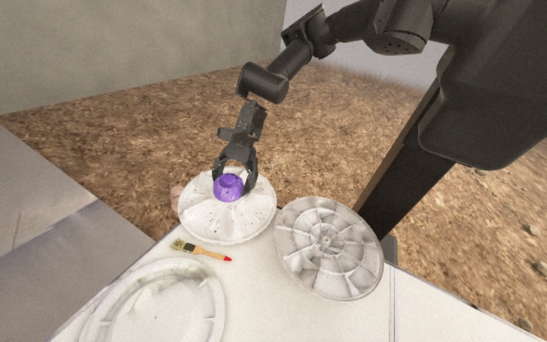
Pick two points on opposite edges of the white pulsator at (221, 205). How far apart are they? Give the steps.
Actual size ~ 31.1 cm
Edges: (177, 205), (276, 205)
Apparent size = 276 - 177 = 99 px
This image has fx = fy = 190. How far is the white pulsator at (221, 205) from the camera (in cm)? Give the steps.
Depth = focal length * actual size / apparent size = 190 * 31.1 / 99 = 59.7 cm
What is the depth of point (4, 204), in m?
1.22
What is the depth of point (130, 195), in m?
1.45
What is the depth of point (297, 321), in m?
0.44
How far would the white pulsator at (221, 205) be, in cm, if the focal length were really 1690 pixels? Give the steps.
Depth = focal length * actual size / apparent size = 1690 * 31.1 / 99 = 530.9 cm
